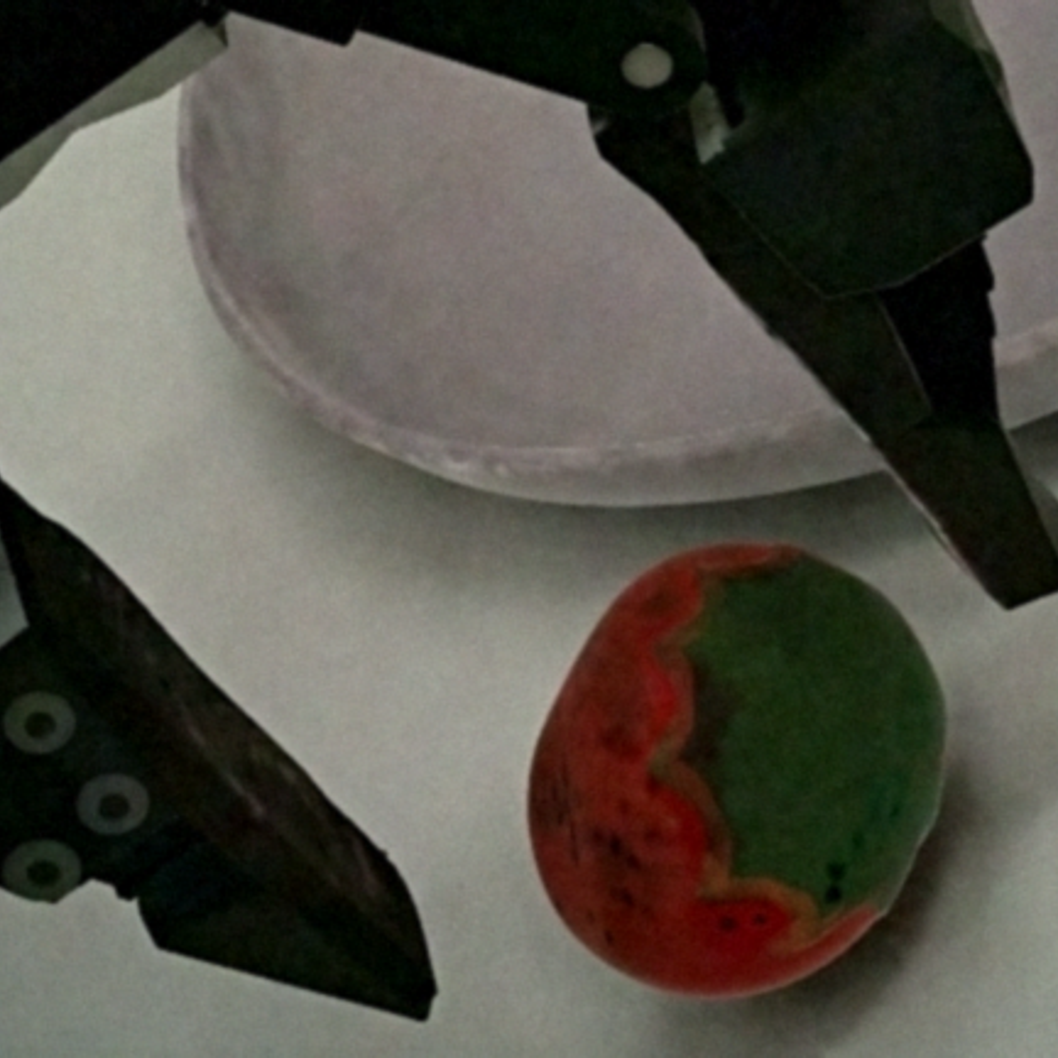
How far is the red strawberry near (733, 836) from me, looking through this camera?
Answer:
0.620 m
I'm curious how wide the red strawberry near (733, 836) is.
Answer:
0.038 m
